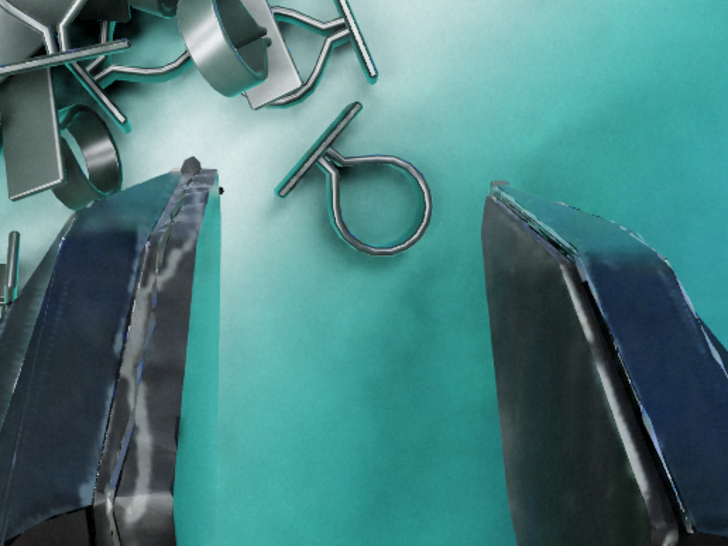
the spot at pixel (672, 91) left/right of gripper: Right
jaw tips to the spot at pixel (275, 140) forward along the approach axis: 2 centimeters
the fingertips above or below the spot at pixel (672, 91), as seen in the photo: Below
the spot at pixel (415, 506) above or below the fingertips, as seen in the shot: Below
